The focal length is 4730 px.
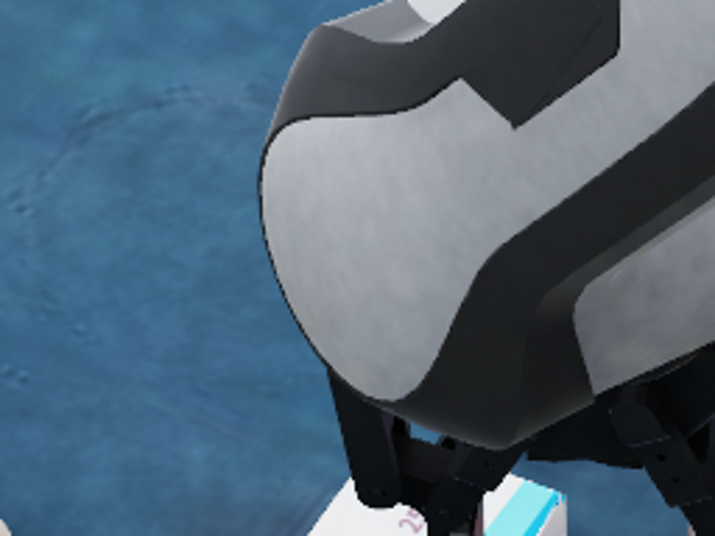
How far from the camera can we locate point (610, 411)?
1.23 m

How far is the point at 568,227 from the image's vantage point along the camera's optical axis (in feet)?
3.10

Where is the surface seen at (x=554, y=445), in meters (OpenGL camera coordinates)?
(0.052, -0.047, -1.250)

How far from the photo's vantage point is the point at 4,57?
168.3 cm

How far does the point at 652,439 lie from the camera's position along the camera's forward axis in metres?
1.23

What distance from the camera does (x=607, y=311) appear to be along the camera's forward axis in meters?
1.00

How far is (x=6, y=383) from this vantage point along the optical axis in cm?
156.7

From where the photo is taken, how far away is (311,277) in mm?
1018

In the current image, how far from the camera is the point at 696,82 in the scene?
0.89 meters

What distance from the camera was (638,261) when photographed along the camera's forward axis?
99.6 cm

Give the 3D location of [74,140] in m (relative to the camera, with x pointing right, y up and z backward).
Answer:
(-0.099, 0.044, -1.650)
